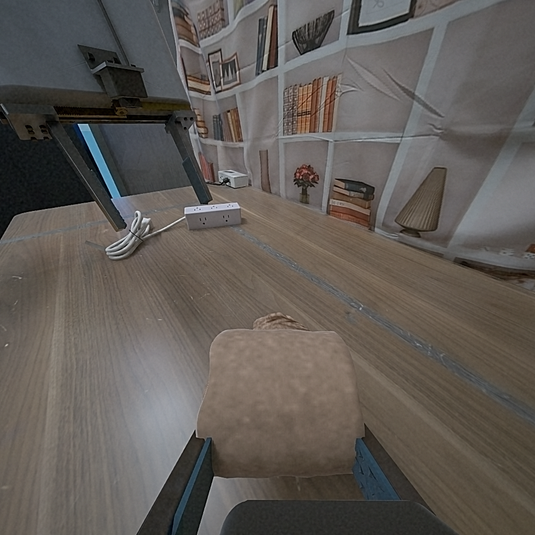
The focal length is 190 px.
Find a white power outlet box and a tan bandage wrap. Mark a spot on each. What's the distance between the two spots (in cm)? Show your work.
White power outlet box: pixel (237, 183), depth ≈ 78.6 cm
Tan bandage wrap: pixel (284, 410), depth ≈ 8.3 cm
Gap in the image plane ≈ 44.0 cm
Depth gap = 78.6 - 8.3 = 70.3 cm
Total distance = sqrt(gap in the image plane^2 + depth gap^2) = sqrt(44.0^2 + 70.3^2) = 82.9 cm
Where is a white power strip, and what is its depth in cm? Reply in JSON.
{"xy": [210, 219], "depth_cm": 48.6}
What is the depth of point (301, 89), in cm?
49.4
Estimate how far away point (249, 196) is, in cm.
72.1
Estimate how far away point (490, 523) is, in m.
0.135
